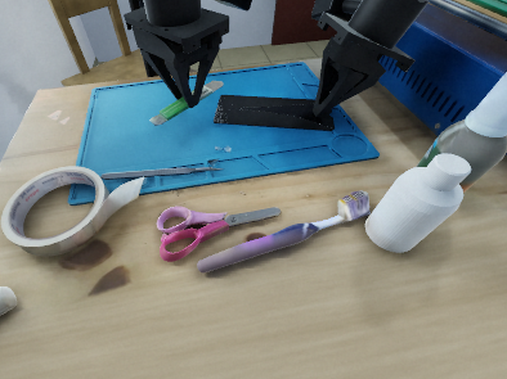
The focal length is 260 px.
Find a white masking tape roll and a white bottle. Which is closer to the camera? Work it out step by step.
White masking tape roll: at (77, 233), depth: about 24.4 cm
White bottle: at (395, 211), depth: about 20.9 cm
Depths: 20.9 < 24.4
Closer to the camera: white bottle
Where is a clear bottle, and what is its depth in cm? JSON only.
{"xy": [492, 122], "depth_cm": 19.7}
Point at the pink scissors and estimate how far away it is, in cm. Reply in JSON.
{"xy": [203, 219], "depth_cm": 26.1}
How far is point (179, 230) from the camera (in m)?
0.261
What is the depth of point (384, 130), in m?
0.347
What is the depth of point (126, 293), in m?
0.228
